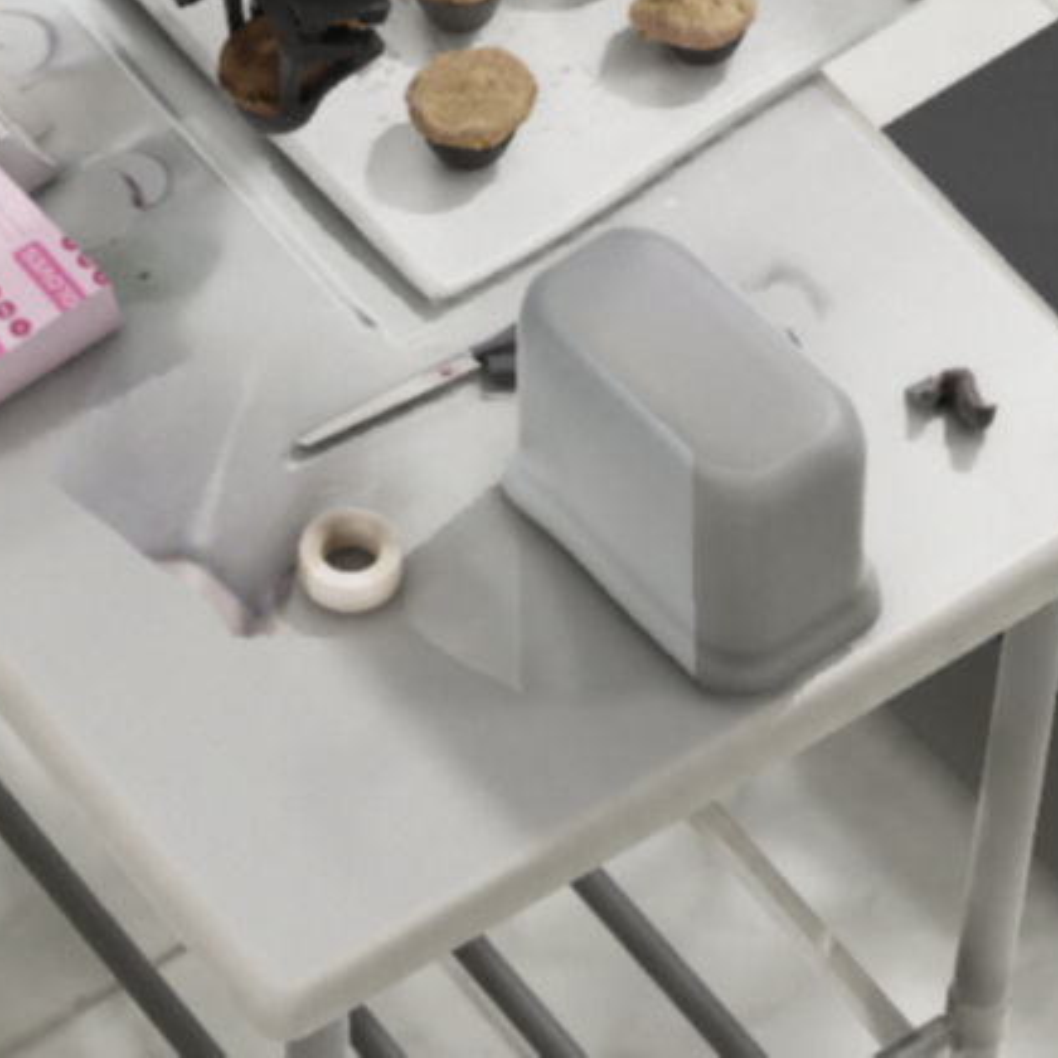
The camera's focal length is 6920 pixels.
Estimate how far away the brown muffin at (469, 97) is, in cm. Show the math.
Real size ~ 7.9 cm
Opposite edges: (433, 151), (503, 49)
Size in the image = sqrt((503 - 433)**2 + (151 - 49)**2) = 124 px
Distance from the camera = focal length * real size / size in the image = 6920 * 7.9 / 124 = 440.9 cm
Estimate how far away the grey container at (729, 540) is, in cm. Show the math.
Real size ~ 29.0 cm
Opposite edges: (524, 295), (868, 630)
Size in the image = sqrt((868 - 524)**2 + (630 - 295)**2) = 480 px
Distance from the camera = focal length * real size / size in the image = 6920 * 29.0 / 480 = 418.1 cm
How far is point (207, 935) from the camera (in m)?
4.03
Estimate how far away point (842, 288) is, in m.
4.34
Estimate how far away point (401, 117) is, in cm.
441.5
